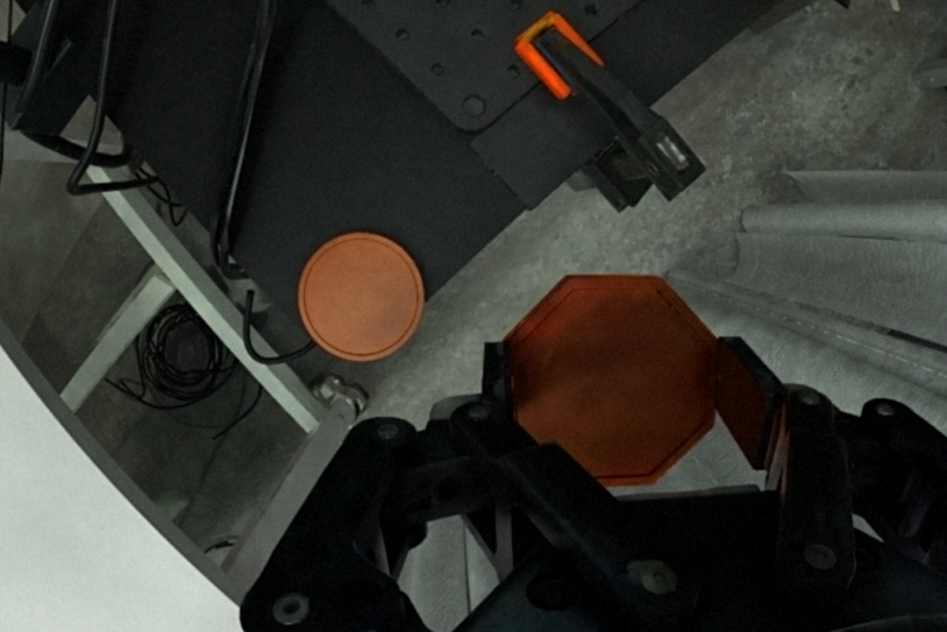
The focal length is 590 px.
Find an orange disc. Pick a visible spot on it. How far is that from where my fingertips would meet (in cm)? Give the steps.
Where the fingertips would meet: at (610, 364), depth ≈ 17.3 cm
Orange disc: at (339, 288), depth ≈ 29.0 cm
Forward = object depth - fingertip depth = 29.0 - 17.3 = 11.7 cm
Right of the fingertips ≈ -11.9 cm
Down from the fingertips ≈ -4.0 cm
Total distance = √(forward² + right² + down²) = √(11.7² + (-11.9)² + (-4.0)²) = 17.2 cm
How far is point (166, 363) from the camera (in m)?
1.101
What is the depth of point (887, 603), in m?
0.072
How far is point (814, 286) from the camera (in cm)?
85.4
